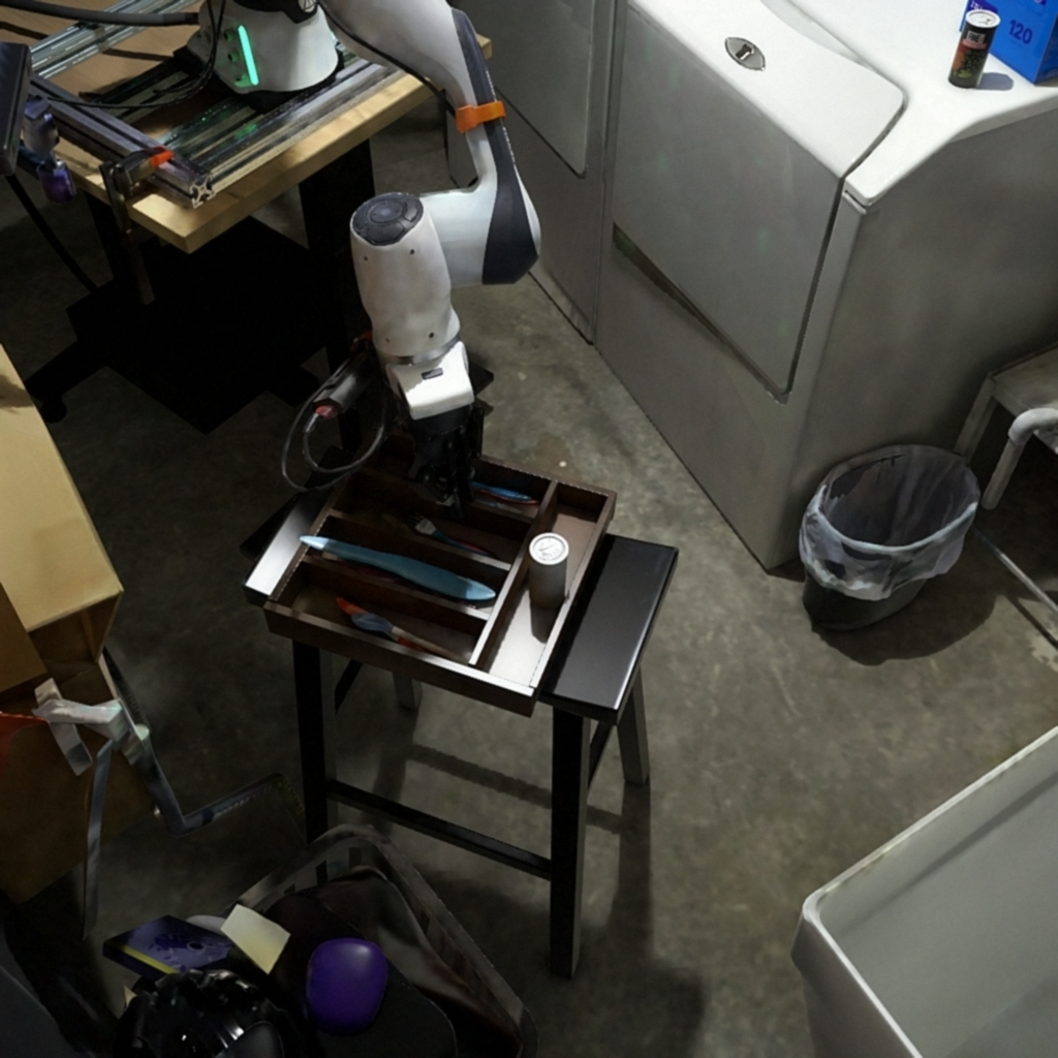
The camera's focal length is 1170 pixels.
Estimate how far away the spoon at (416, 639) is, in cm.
127.6
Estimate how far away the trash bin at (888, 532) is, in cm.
215.9
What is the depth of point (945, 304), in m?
1.81
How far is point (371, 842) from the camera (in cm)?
162.2
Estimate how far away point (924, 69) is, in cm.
159.1
